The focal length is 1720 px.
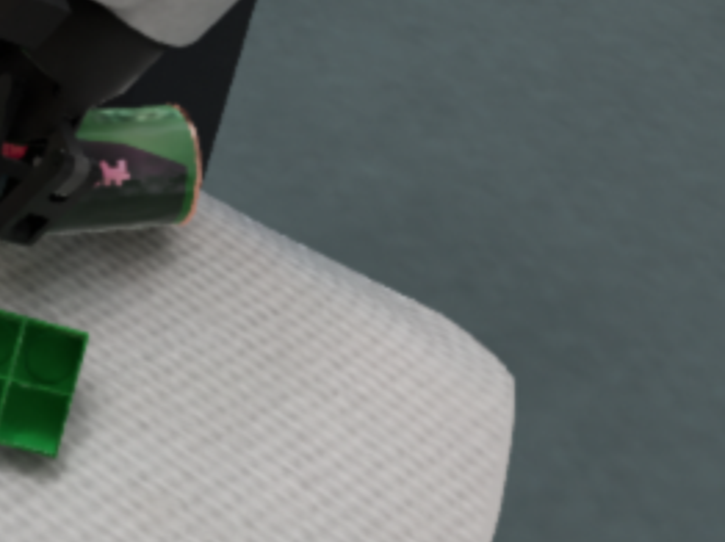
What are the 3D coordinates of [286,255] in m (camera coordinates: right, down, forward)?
(-0.041, -0.008, 0.938)

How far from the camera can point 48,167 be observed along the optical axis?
0.77 metres

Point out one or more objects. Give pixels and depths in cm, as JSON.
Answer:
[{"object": "green container", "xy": [4, 358], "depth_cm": 78.9}]

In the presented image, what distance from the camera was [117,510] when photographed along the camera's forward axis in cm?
76.6

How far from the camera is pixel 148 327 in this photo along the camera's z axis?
33.96 inches

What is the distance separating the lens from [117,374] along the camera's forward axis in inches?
32.71

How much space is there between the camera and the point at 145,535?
76.0cm

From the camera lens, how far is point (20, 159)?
0.82 metres

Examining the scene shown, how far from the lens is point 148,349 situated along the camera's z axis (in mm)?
850

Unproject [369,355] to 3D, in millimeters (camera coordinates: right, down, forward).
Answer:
(3, 44, 896)

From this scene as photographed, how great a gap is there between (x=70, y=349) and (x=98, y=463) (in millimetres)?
55

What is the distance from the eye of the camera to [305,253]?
3.100 ft
